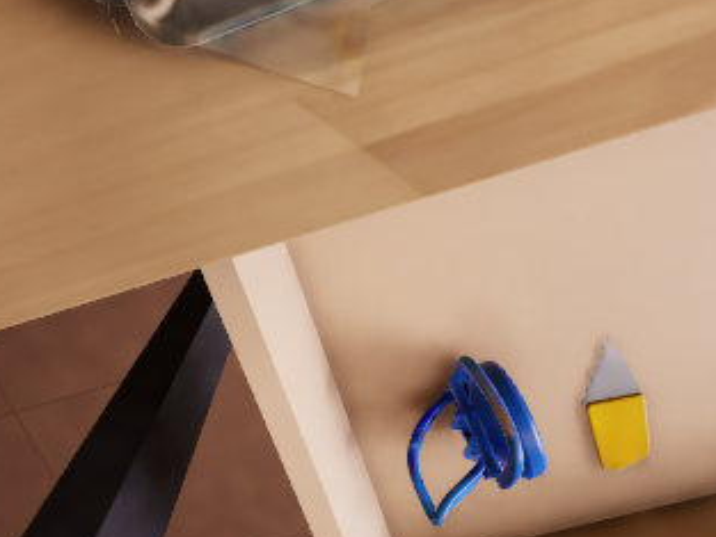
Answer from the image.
How far apart are the blue suction cup @ <492, 403> and the spot at pixel <8, 414> in real space, point to point? Tell me briefly.
Around 0.984 metres, point to point.

Does the camera see the blue suction cup @ <492, 403> from a shorter distance than the spot at pixel <158, 407>? (yes/no)
yes

How far off is the spot at pixel <8, 414> from whoever took this picture? Tell me briefly.
About 0.979 metres.

camera to the spot at pixel <72, 430> distance pls
Tell me briefly.
The depth is 0.993 metres.

The spot at pixel <53, 62> closer than 0.08 metres to the lens? (yes/no)
no

Estimate depth: the spot at pixel <104, 28>. Tell me briefly.
It's roughly 0.124 metres from the lens.

Using depth, how far is the spot at pixel <158, 407> from the spot at pixel <296, 206>? Tell me briefly.
The distance is about 0.244 metres.

